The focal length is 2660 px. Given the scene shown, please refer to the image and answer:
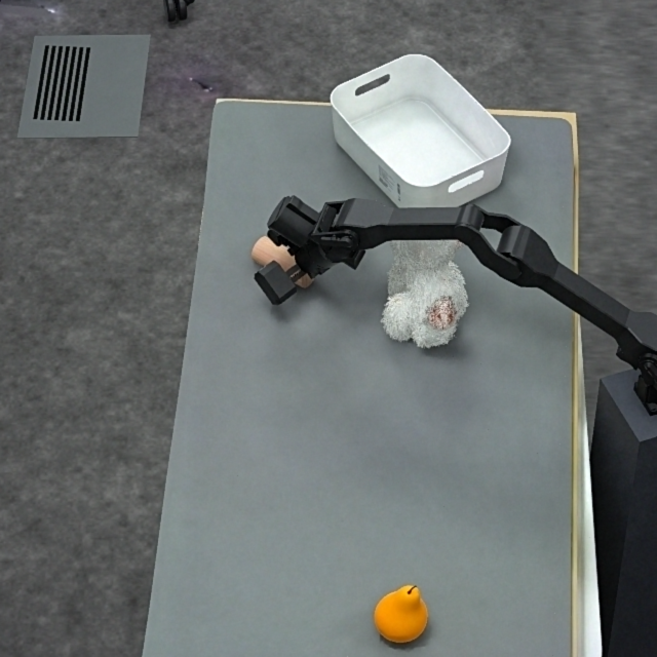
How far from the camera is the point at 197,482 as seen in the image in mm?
3995

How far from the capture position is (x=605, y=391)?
414.5 cm

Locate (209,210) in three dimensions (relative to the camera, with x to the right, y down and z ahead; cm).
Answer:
(-19.6, -19.4, 439.2)

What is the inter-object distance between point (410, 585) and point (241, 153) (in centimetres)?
95.0

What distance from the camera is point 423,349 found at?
13.731ft

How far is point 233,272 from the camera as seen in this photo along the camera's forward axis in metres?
4.30

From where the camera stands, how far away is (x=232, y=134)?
451.8 centimetres

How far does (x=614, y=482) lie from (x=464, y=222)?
0.55 metres

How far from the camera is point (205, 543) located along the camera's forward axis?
12.848 feet

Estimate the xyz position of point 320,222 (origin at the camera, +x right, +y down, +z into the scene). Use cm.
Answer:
(-1.2, -16.2, 405.1)

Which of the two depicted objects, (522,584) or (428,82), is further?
(428,82)

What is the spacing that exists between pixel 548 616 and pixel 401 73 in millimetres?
1122

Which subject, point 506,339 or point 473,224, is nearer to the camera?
point 473,224

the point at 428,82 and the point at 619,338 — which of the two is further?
the point at 428,82

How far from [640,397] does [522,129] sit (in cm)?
63.9

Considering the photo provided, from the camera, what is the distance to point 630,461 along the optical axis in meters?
4.12

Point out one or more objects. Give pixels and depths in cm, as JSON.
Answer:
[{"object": "white plush toy", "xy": [421, 301], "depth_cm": 413.5}, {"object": "white container", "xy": [433, 127], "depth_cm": 453.2}, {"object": "orange pear", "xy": [395, 625], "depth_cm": 375.7}]

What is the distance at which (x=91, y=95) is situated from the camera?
18.766ft
